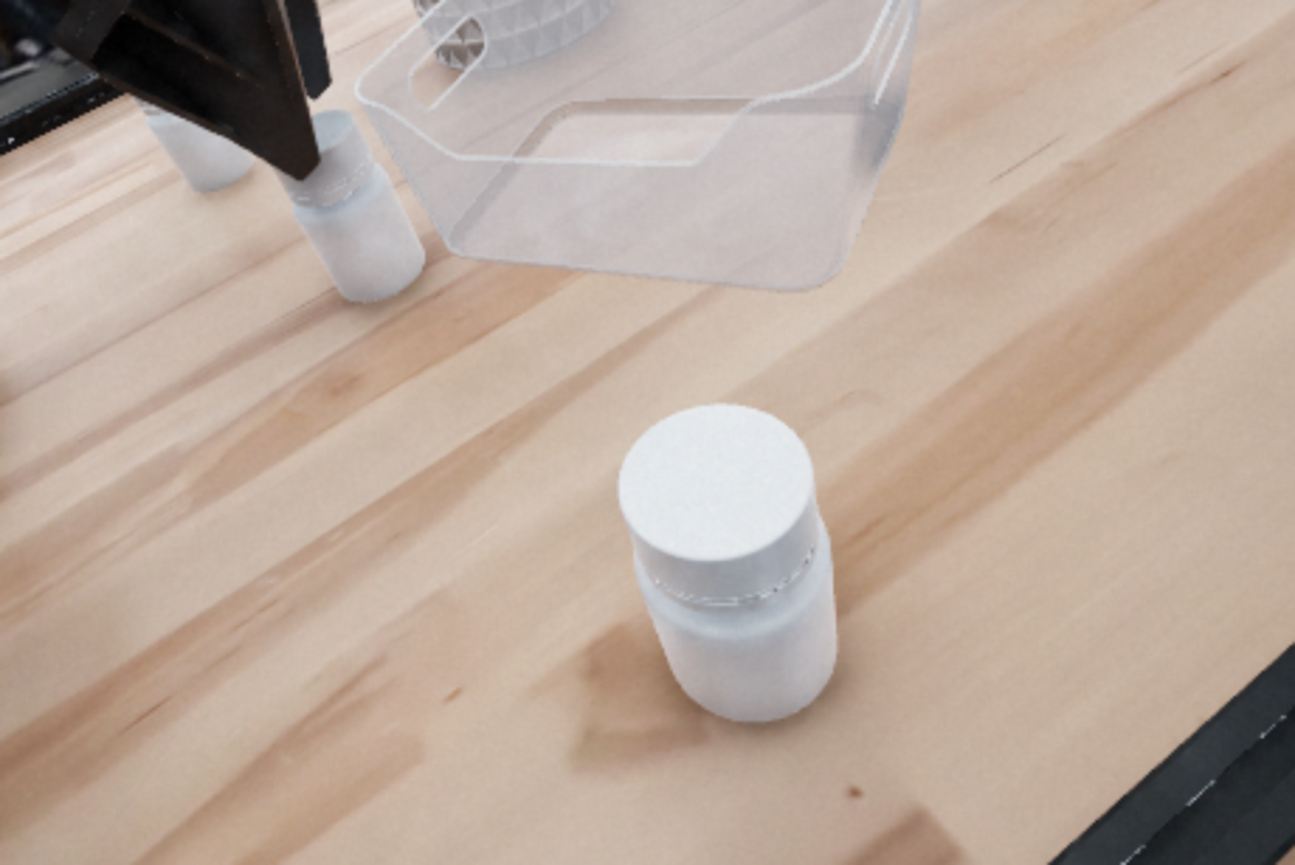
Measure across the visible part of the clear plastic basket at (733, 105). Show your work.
True size ≈ 20.2 cm
Edge pixels: (389, 45), (906, 99)
Size in the image = √((906 - 389)² + (99 - 45)²) = 520 px
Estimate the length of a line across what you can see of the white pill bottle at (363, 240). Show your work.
True size ≈ 4.6 cm
Edge pixels: (343, 200), (391, 295)
Size in the image = √((391 - 343)² + (295 - 200)²) = 106 px
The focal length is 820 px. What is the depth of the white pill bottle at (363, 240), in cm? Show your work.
Distance from the camera = focal length × true size / size in the image = 820 × 4.6 / 106 = 35.6 cm
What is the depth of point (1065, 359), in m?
0.242
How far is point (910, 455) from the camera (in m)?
0.234
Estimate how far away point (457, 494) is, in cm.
27.1
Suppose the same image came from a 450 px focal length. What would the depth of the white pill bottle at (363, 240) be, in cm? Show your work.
Distance from the camera = focal length × true size / size in the image = 450 × 4.6 / 106 = 19.5 cm
